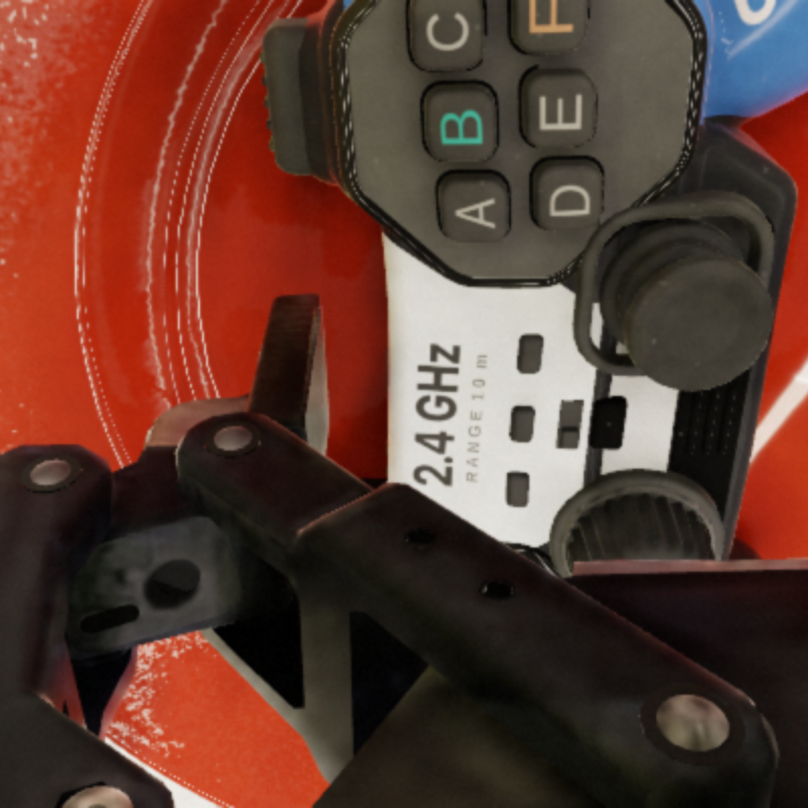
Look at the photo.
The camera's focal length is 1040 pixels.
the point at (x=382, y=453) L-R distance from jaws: left by 34 millimeters
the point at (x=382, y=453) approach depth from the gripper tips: 13 millimeters
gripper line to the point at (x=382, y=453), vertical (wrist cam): down by 36 millimeters
